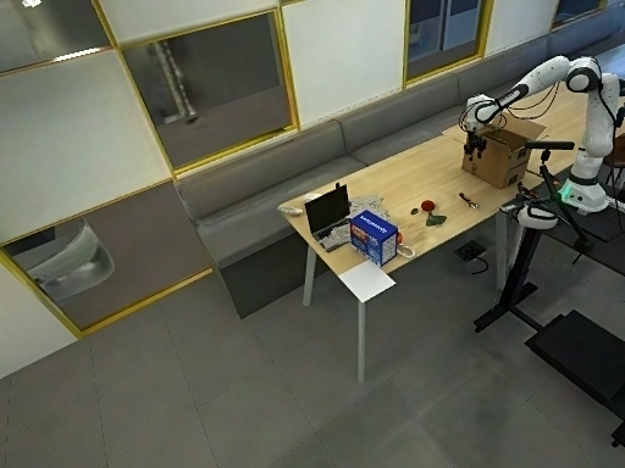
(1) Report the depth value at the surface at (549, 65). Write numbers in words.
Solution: One hundred sixty centimetres.
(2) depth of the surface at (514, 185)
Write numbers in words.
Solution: Two hundred twenty-six centimetres.
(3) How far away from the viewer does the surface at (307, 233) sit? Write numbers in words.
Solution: Two hundred sixteen centimetres.
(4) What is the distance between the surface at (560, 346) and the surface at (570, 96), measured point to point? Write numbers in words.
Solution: Two hundred seventeen centimetres.
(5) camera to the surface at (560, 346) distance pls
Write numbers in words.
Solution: Two hundred twenty-eight centimetres.
